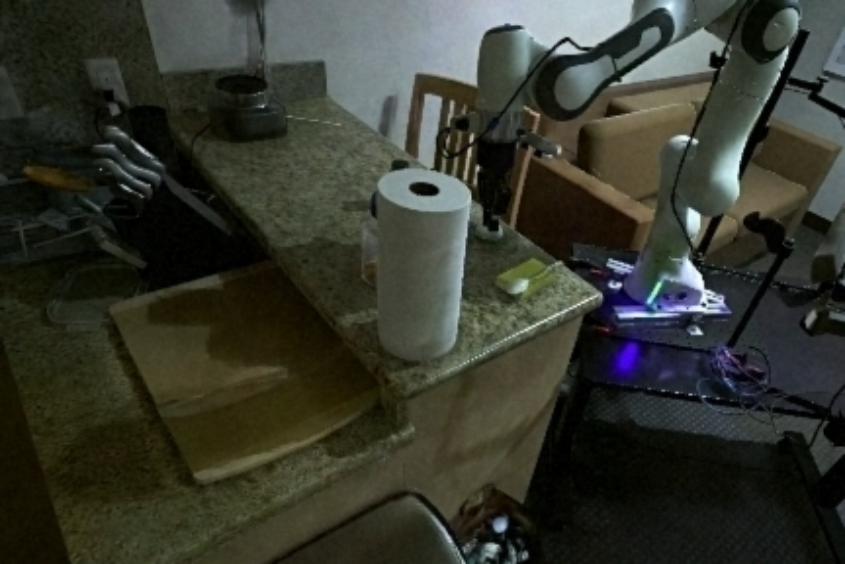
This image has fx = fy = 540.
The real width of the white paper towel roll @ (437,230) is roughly thirteen centimetres.
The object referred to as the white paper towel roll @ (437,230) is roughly thirty centimetres long.
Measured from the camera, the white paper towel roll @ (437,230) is seventy-five centimetres away.
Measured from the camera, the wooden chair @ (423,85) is one hundred eighty-two centimetres away.
